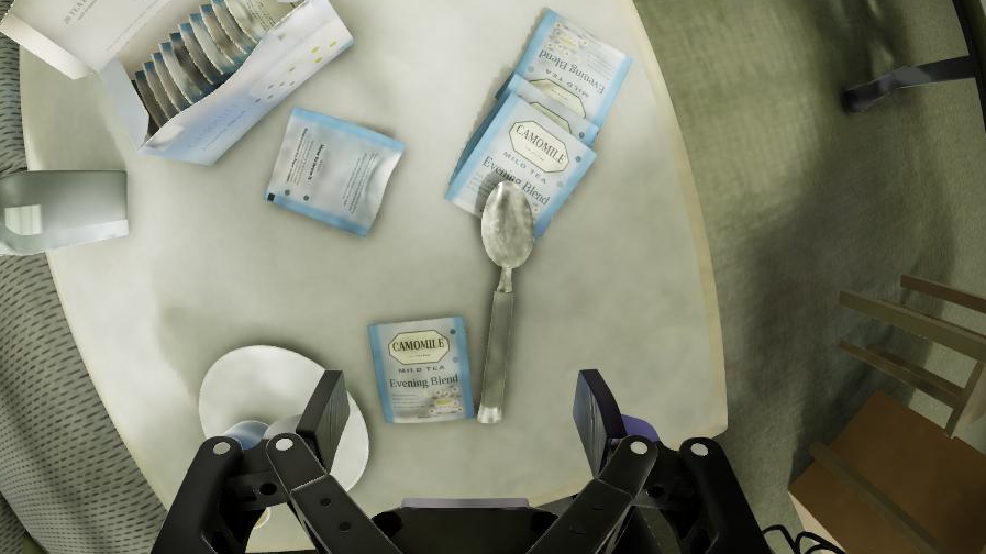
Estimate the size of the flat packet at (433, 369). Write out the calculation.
Physical size ~ 6.5 cm
Edge pixels: (375, 376), (469, 366)
Apparent size = sqrt((469 - 375)**2 + (376 - 366)**2) = 95 px
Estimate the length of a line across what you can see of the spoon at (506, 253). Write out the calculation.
Physical size ~ 13.4 cm
Edge pixels: (504, 385), (508, 180)
Apparent size = sqrt((508 - 504)**2 + (385 - 180)**2) = 205 px
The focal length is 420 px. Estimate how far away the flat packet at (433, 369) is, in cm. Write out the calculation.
Depth = focal length * physical size / apparent size = 420 * 6.5 / 95 = 28.7 cm
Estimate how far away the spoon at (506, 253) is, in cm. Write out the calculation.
Depth = focal length * physical size / apparent size = 420 * 13.4 / 205 = 27.5 cm
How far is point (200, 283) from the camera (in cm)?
26.9
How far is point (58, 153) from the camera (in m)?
0.244
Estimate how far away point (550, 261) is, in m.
0.268
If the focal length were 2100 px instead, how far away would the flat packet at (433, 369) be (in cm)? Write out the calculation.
Depth = focal length * physical size / apparent size = 2100 * 6.5 / 95 = 143.7 cm
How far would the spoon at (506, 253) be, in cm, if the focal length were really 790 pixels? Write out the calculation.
Depth = focal length * physical size / apparent size = 790 * 13.4 / 205 = 51.6 cm
